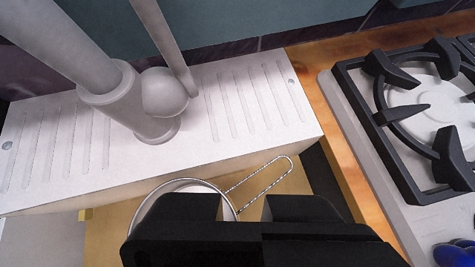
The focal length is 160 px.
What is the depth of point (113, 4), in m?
0.093
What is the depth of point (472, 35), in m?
0.176
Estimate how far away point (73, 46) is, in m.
0.073
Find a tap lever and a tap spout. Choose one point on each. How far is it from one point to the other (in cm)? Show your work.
Tap lever: at (148, 7), depth ≈ 7.2 cm
Tap spout: at (60, 33), depth ≈ 6.7 cm
Offset across the image ≈ 3.8 cm
Depth offset = 7.2 - 6.7 = 0.5 cm
Distance = sqrt(offset across the image^2 + depth offset^2) = sqrt(3.8^2 + 0.5^2) = 3.8 cm
